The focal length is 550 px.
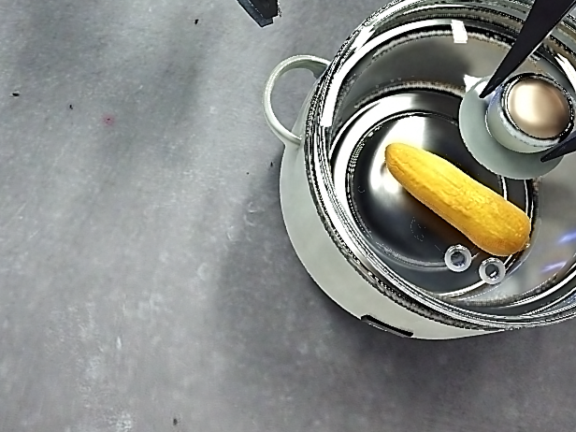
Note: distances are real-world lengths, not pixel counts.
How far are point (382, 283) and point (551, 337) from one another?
0.231 meters

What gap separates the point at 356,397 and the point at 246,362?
9.7 cm

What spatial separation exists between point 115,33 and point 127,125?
97mm

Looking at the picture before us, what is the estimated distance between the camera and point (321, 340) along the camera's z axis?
482 mm

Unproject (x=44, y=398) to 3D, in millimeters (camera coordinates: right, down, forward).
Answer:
(-197, 147, 442)

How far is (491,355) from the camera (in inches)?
19.65

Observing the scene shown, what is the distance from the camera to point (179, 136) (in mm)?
504

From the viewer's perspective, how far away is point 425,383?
0.486 meters

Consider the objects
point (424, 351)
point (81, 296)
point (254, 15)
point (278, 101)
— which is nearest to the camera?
point (254, 15)

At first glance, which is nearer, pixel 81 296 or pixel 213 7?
pixel 81 296

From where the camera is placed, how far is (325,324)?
485 mm

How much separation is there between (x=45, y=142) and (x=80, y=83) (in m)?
0.065

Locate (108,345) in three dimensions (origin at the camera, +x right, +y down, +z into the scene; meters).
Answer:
(-0.151, 0.108, 0.457)

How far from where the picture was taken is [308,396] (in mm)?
471

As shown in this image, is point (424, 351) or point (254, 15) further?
point (424, 351)

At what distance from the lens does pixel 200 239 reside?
48.6 cm

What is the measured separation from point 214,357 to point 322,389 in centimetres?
9.4

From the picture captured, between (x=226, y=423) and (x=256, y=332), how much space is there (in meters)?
0.076

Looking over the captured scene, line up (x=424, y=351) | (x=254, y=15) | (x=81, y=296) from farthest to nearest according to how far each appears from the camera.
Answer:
(x=424, y=351) > (x=81, y=296) > (x=254, y=15)

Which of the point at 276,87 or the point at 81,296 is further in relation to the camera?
the point at 276,87

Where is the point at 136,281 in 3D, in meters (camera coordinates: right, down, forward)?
(-0.131, 0.056, 0.471)

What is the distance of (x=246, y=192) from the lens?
50.1cm

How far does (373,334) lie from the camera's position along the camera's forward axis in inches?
19.26
